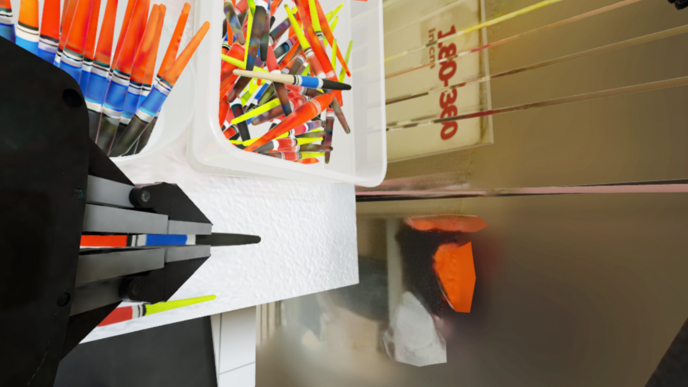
Question: Compute the depth of the spot at (92, 8) in camera coordinates.
Answer: Approximately 14.7 cm.

Question: For this image, determine the depth of the fishing float seen at (303, 41).
Answer: Estimated at 26.2 cm.

Question: From where this photo was taken, how far away is the spot at (31, 25)?
Answer: The camera is 13.5 cm from the spot at (31, 25).

Question: From where the camera stands, is the spot at (280, 156) or the spot at (127, 97) closer?
Answer: the spot at (127, 97)

Question: What's the 3D distance the spot at (127, 97) to the fishing float seen at (303, 41)?
Answer: Around 16.0 cm.

Question: From the camera's point of view, is the spot at (124, 356) more than 30 cm away?
Answer: yep

Question: Tell me how far into the scene the spot at (224, 107) sits, measured from the camera.
Answer: Around 22.6 cm.

Question: How far does the camera sit from the spot at (420, 307)?
Answer: Somewhere near 50.8 cm.

